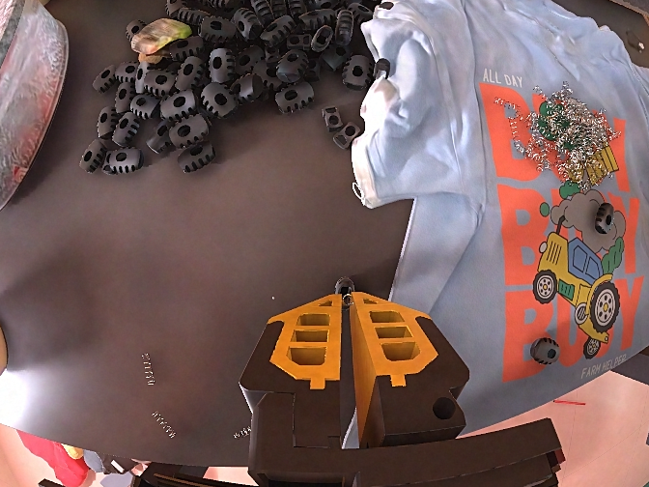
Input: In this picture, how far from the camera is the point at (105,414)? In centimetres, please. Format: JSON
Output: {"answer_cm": 16.4}
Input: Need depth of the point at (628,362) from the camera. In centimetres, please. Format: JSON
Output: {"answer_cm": 28.1}
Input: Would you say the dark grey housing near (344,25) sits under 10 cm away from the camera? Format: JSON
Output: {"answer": false}
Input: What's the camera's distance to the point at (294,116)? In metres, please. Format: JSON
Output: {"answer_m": 0.169}
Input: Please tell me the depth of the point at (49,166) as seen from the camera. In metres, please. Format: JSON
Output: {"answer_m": 0.169}
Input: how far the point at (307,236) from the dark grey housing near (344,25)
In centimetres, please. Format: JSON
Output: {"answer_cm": 11.7}
